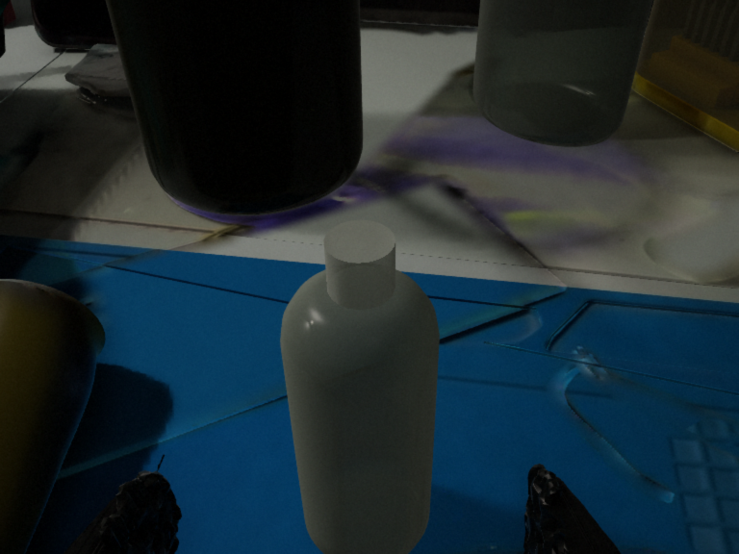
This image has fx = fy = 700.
Measured along the approach axis, the fingertips are short of the small white bottle @ 369,440 by nine millimetres.
Straight-line range from the fingertips to the case @ 722,134: two hundred thirty-six millimetres.
Only counting the approach direction, the surface at 584,295 is forward of the fingertip plane by ninety-six millimetres.
In this image, the surface at 280,467 sits on the gripper's left.
The horizontal offset in the image from the tool tip to the small white bottle @ 369,440 is four millimetres right.
The left/right displacement of the surface at 237,376 relative to the tool tip is thirty-two millimetres left.
With respect to the fingers, the surface at 584,295 is located on the right.
The fingertips would draw even with the surface at 237,376 after a forward move of sixty-six millimetres.
